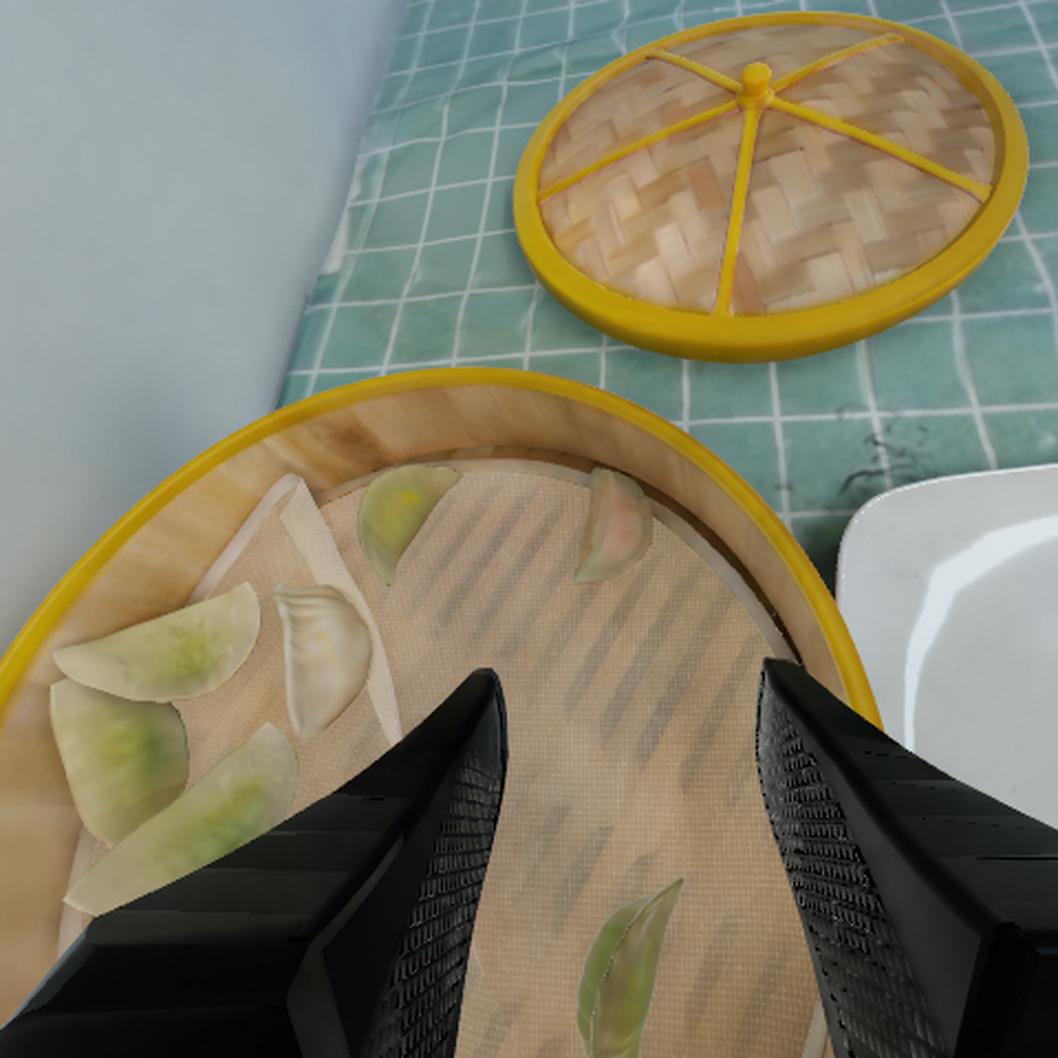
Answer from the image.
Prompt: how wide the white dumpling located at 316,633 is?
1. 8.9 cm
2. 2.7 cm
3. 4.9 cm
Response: 2.

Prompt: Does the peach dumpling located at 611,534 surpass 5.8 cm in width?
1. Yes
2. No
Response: 2.

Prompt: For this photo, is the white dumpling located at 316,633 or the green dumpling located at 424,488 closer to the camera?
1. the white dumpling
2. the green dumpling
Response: 1.

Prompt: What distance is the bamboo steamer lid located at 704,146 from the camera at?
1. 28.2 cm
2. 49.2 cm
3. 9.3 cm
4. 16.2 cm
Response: 1.

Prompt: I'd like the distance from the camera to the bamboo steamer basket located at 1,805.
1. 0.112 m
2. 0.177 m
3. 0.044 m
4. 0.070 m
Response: 2.

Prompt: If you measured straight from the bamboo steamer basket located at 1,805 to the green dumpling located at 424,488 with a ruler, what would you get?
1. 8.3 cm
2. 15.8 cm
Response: 2.

